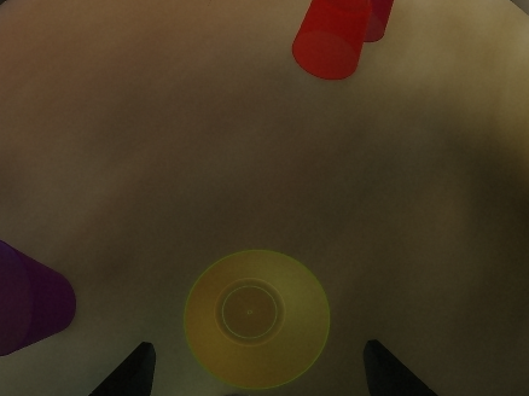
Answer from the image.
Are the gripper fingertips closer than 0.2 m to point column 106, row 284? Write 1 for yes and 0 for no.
1
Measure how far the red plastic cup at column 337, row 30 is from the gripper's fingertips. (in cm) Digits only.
26.0
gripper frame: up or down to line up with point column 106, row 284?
down
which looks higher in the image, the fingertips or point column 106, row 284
point column 106, row 284
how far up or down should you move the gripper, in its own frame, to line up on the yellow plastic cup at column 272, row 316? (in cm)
down 7.5
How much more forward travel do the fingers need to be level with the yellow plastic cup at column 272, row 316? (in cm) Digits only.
9.3
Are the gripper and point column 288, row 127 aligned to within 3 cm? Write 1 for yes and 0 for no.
0
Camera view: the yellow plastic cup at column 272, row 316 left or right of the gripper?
right
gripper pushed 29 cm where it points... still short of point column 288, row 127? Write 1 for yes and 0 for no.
0
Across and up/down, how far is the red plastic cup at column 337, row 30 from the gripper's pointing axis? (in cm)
right 7.4, then up 13.6
